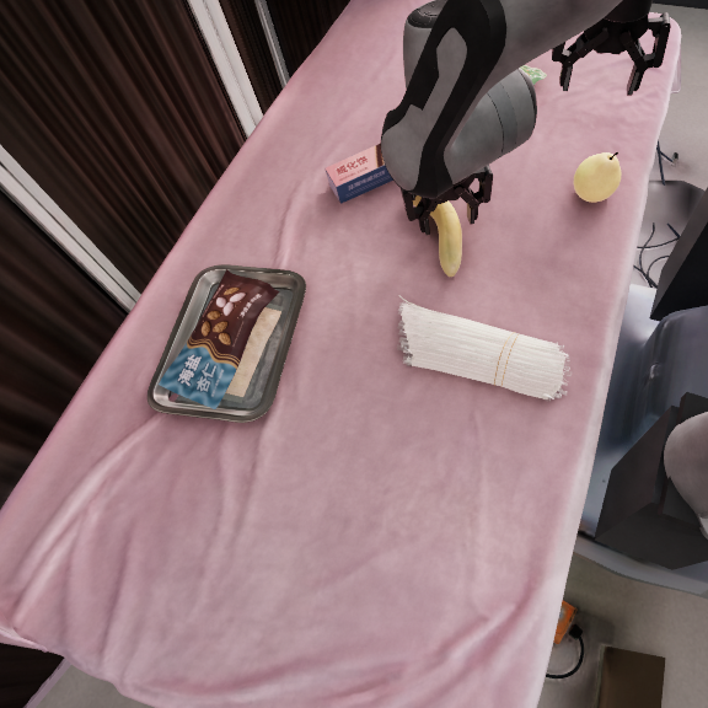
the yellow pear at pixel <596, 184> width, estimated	7.2 cm
